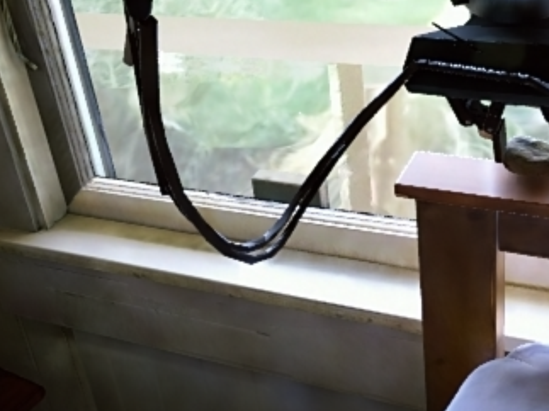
The distance from the camera to pixel <26, 252> is 111.4 centimetres.
The distance from the camera to pixel <22, 140> is 105.7 centimetres.
The distance from the camera to pixel <257, 206> is 101.8 centimetres.
The distance from the camera to pixel <192, 333> is 110.1 centimetres.
The distance from the camera to pixel <145, 73> is 32.0 centimetres.
The distance from the camera to pixel <371, 379> is 99.8 centimetres.
The estimated distance from pixel <22, 140> to pixel <145, 73> is 78.9 centimetres.
